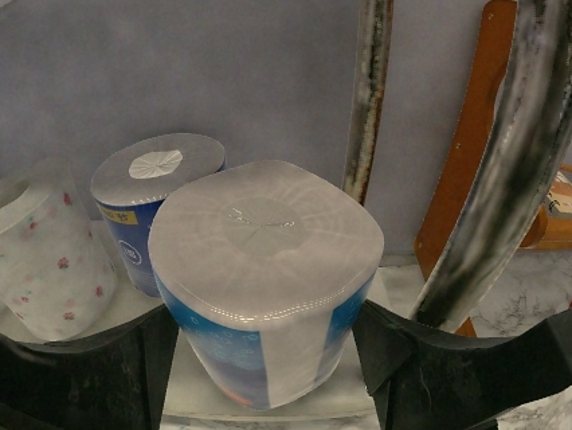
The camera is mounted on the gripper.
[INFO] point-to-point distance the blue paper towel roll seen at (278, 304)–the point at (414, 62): 24.3cm.
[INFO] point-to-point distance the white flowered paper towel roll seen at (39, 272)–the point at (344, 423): 26.4cm.
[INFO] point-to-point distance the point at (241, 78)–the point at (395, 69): 13.8cm.
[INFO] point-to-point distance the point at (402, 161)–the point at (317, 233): 21.2cm.
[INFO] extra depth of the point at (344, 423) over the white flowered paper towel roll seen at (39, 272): 5.9cm.
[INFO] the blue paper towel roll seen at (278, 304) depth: 9.7cm.
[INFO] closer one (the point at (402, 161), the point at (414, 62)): The point at (414, 62).
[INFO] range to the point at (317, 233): 12.7cm.
